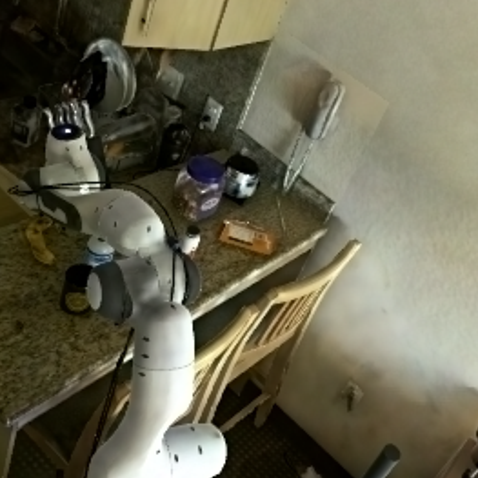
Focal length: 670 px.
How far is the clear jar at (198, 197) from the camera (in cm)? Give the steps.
Actual size: about 14.4 cm
Endpoints: (172, 189), (217, 204)
Size in the image = sqrt((217 - 172)^2 + (204 - 189)^2) = 47 px
Distance from the camera = focal length * actual size / size in the image = 670 * 14.4 / 47 = 205.3 cm
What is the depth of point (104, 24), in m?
2.644
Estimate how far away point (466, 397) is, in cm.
218.3
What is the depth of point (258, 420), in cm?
270.7
